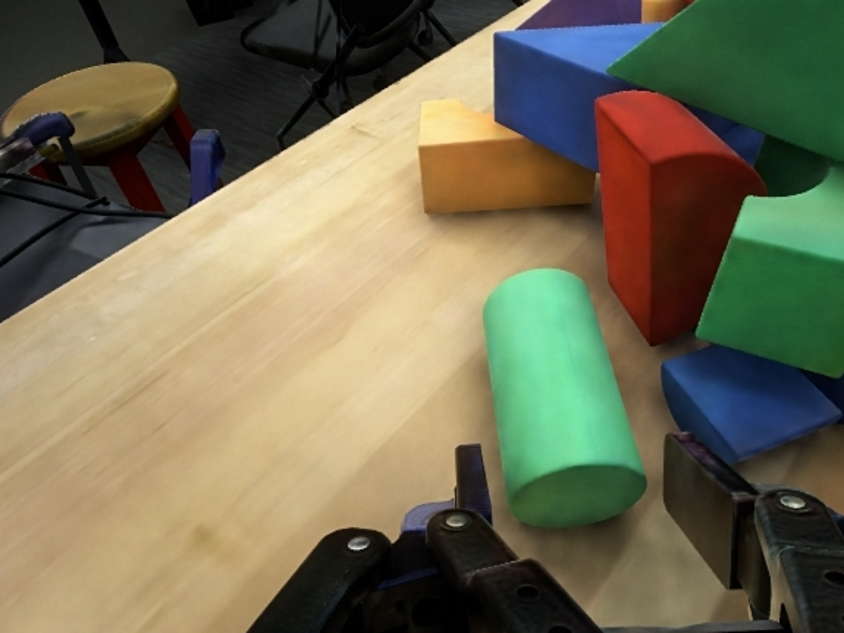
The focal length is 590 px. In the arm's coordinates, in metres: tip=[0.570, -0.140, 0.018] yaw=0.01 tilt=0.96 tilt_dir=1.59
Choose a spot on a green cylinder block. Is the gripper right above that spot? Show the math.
Green cylinder block: pixel (549, 335)
Where the gripper would land: (563, 504)
Gap right in the picture ~ -0.001 m
Gap up in the picture ~ 0.036 m
Picture right, in the arm's axes = (cos(yaw), sin(yaw)) = (cos(0.01), sin(0.01)) = (1.000, 0.010)
Picture up, in the arm's axes = (-sin(yaw), cos(yaw)) = (-0.010, 1.000)
Move = gap right * picture right + gap up * picture up = -0.001 * (1.000, 0.010) + 0.036 * (-0.010, 1.000) = (-0.001, 0.036) m
Goal = tip + move = (0.570, -0.140) + (-0.001, 0.036) = (0.569, -0.104) m
Length of the move = sqrt((-0.001)**2 + 0.036**2) = 0.036 m
Lined up (within 0.02 m)? 0.036 >= 0.02, so no
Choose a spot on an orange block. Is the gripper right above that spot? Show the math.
Orange block: pixel (474, 178)
Where the gripper would land: (563, 504)
Gap right in the picture ~ -0.016 m
Gap up in the picture ~ 0.147 m
Picture right, in the arm's axes = (cos(yaw), sin(yaw)) = (cos(0.01), sin(0.01)) = (1.000, 0.010)
Picture up, in the arm's axes = (-sin(yaw), cos(yaw)) = (-0.010, 1.000)
Move = gap right * picture right + gap up * picture up = -0.016 * (1.000, 0.010) + 0.147 * (-0.010, 1.000) = (-0.017, 0.147) m
Goal = tip + move = (0.570, -0.140) + (-0.017, 0.147) = (0.553, 0.007) m
Length of the move = sqrt((-0.017)**2 + 0.147**2) = 0.148 m
Lined up (within 0.02 m)? 0.148 >= 0.02, so no
